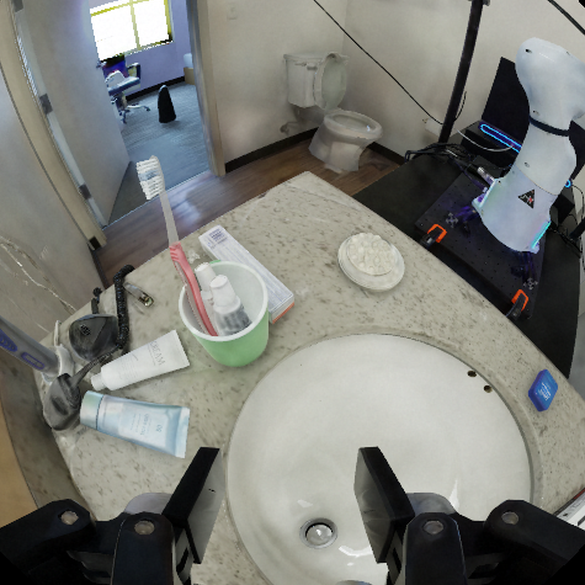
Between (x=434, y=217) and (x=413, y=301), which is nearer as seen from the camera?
(x=413, y=301)

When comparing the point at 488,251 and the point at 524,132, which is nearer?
the point at 488,251

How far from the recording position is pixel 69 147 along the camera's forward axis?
1003 mm

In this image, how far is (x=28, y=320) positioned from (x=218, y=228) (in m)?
0.39

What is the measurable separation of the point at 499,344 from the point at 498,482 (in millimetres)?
214

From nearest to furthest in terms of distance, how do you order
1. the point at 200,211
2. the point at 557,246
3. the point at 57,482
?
the point at 57,482, the point at 557,246, the point at 200,211

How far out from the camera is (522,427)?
0.24m

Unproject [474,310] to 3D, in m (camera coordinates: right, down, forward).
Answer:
(0.251, 0.029, 0.322)

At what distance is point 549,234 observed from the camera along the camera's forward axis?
537mm

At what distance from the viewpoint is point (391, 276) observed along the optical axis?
1.104ft

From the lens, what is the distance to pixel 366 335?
0.34m

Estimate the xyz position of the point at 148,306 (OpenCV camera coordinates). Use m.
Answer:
(-0.174, 0.018, 0.302)

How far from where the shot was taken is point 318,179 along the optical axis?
1.486ft

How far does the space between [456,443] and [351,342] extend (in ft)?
0.79

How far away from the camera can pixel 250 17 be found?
1019mm

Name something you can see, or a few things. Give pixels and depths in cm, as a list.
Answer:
- white tube (115, 372): 23.5 cm
- electric toothbrush (11, 345): 16.4 cm
- light blue tube (149, 418): 22.9 cm

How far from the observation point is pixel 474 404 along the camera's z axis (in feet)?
1.05

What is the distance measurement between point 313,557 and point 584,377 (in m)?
1.11
